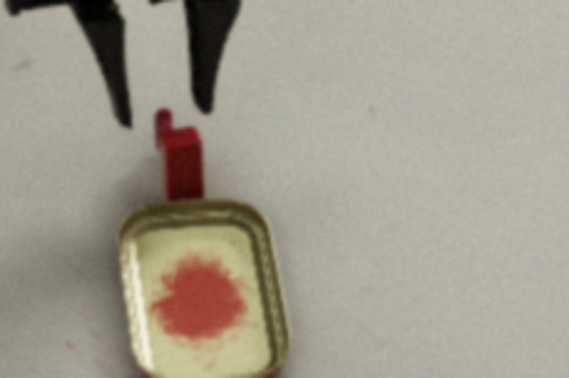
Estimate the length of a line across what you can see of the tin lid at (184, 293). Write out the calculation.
True span ≈ 8.6 cm
Edges: (124, 302), (280, 280)
Span in pixels = √((280 − 124)² + (302 − 280)²) = 158 px
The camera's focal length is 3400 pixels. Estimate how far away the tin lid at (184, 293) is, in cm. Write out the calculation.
Distance = focal length × true span ÷ span in pixels = 3400 × 8.6 ÷ 158 = 185.1 cm
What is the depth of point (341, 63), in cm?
201.0
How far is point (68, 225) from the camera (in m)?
1.897
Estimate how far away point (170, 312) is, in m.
1.848
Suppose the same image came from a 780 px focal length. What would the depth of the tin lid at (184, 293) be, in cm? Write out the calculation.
Distance = focal length × true span ÷ span in pixels = 780 × 8.6 ÷ 158 = 42.5 cm
